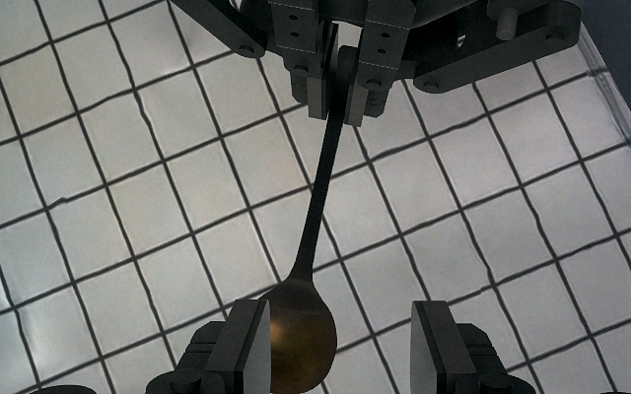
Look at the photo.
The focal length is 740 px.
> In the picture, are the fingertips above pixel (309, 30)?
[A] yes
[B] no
B
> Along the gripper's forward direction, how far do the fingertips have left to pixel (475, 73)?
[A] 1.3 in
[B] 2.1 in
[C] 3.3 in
C
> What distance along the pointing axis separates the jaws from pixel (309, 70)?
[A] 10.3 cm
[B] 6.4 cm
A
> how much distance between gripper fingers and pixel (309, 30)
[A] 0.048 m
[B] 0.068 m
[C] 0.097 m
C
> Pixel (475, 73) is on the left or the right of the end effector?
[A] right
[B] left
A
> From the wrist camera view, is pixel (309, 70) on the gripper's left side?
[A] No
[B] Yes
B
